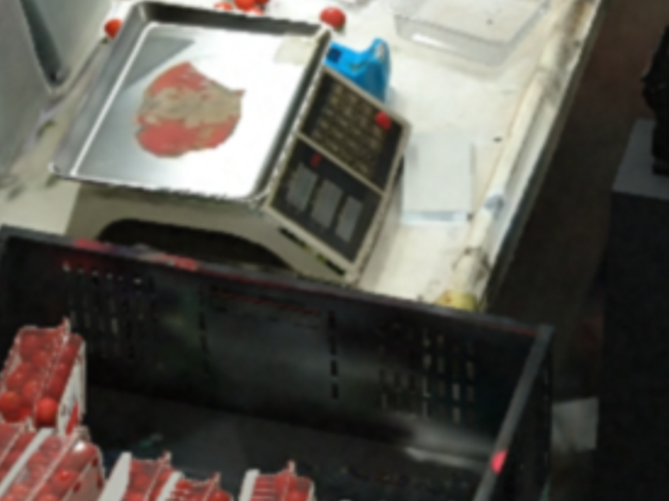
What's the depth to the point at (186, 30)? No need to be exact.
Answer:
324 cm
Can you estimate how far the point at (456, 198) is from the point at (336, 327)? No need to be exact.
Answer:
27 cm
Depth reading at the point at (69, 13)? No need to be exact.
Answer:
328 cm
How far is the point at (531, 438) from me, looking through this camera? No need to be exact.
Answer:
295 cm
